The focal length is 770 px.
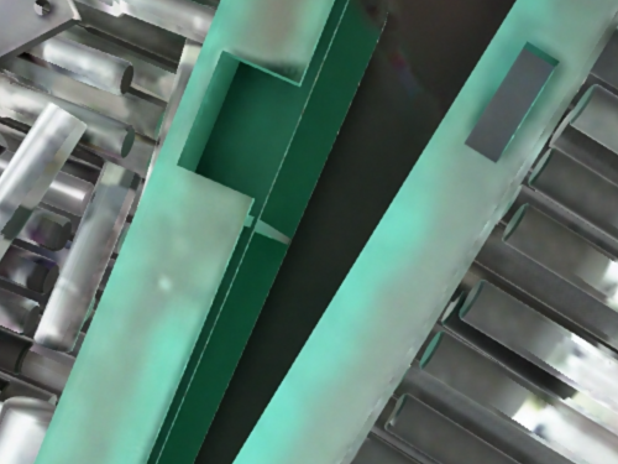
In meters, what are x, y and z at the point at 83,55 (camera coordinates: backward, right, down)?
(-0.215, -0.061, -0.047)

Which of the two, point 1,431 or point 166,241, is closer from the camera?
point 166,241

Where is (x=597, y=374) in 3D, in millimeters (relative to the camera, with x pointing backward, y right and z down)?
(-174, 67, 33)

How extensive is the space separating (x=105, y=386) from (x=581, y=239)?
11.2cm

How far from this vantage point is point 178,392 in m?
0.169

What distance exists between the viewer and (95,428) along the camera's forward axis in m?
0.141

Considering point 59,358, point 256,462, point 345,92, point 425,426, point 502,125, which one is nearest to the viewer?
point 256,462

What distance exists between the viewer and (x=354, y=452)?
137 mm

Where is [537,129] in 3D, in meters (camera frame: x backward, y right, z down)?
(-0.139, 0.041, -0.018)

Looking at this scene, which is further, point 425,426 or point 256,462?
point 425,426

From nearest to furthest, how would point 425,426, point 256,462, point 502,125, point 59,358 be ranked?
point 256,462, point 502,125, point 425,426, point 59,358

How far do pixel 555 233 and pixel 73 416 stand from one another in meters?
0.112

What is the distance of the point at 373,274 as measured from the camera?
5.44 inches

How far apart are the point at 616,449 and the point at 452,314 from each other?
0.049 metres

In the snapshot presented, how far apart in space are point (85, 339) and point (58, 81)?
10.8cm

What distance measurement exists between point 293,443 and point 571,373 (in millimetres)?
75

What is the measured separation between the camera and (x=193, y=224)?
0.141 metres

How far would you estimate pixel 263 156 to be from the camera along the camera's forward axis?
0.558 ft

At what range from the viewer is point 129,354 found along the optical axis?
14.1 centimetres

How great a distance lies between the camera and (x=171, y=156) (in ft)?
0.466

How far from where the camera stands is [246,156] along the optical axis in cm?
17.0

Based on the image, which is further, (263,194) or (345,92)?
(345,92)

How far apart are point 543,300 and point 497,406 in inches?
1.21
